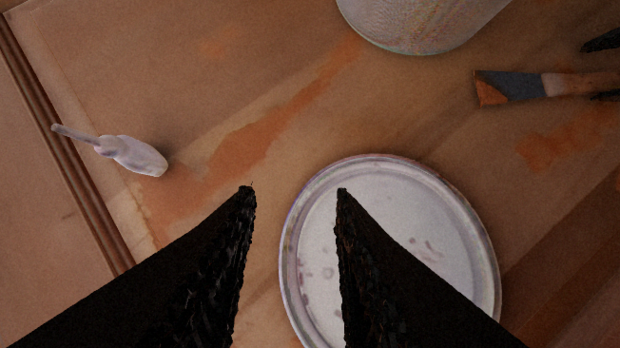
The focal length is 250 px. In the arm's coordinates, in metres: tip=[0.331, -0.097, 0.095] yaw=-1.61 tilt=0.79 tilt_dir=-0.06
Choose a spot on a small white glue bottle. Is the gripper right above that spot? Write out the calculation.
Small white glue bottle: pixel (143, 154)
Where the gripper would land: (293, 200)
Error right in the image ≈ -0.121 m
Error up in the image ≈ 0.030 m
Image right, in the arm's axes = (cos(yaw), sin(yaw)) = (cos(-1.61), sin(-1.61)) = (-0.039, -0.999)
Image up, in the arm's axes = (-sin(yaw), cos(yaw)) = (0.999, -0.039)
Move = error right × image right + error up × image up = -0.121 × (-0.039, -0.999) + 0.030 × (0.999, -0.039) = (0.035, 0.120) m
Goal = tip + move = (0.331, -0.097) + (0.035, 0.120) = (0.366, 0.023) m
Length of the move = √(0.035² + 0.120²) = 0.125 m
Lined up (within 0.02 m)? 0.125 ≥ 0.02, so no
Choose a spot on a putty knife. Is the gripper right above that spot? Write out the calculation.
Putty knife: pixel (513, 87)
Where the gripper would land: (293, 200)
Error right in the image ≈ 0.216 m
Error up in the image ≈ 0.121 m
Image right, in the arm's axes = (cos(yaw), sin(yaw)) = (cos(-1.61), sin(-1.61)) = (-0.039, -0.999)
Image up, in the arm's axes = (-sin(yaw), cos(yaw)) = (0.999, -0.039)
Move = error right × image right + error up × image up = 0.216 × (-0.039, -0.999) + 0.121 × (0.999, -0.039) = (0.112, -0.221) m
Goal = tip + move = (0.331, -0.097) + (0.112, -0.221) = (0.443, -0.318) m
Length of the move = √(0.112² + (-0.221)²) = 0.248 m
Lined up (within 0.02 m)? 0.248 ≥ 0.02, so no
